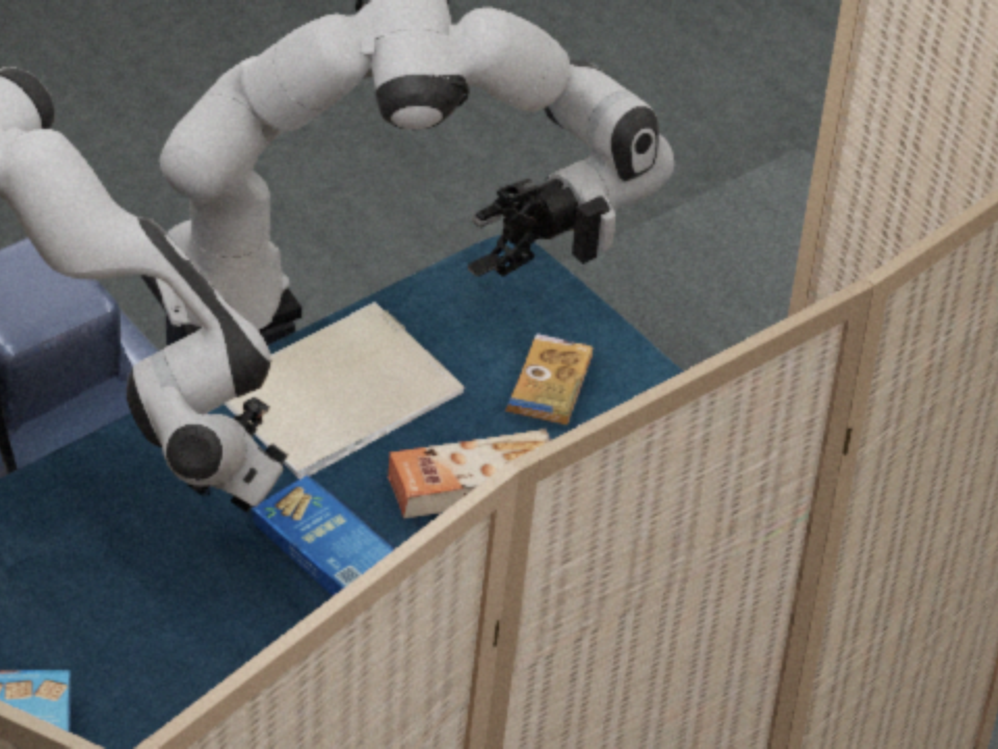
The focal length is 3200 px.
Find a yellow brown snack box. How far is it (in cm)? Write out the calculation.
Pixel: (562, 369)
Opposite edges: (521, 369), (579, 390)
Span in the image = √((579 − 521)² + (390 − 369)²) = 62 px
Actual span ≈ 8.9 cm
Distance from the camera = focal length × actual span ÷ span in the image = 3200 × 8.9 ÷ 62 = 459.4 cm
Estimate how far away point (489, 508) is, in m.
3.129
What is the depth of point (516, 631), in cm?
332.8
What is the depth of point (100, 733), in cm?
408.0
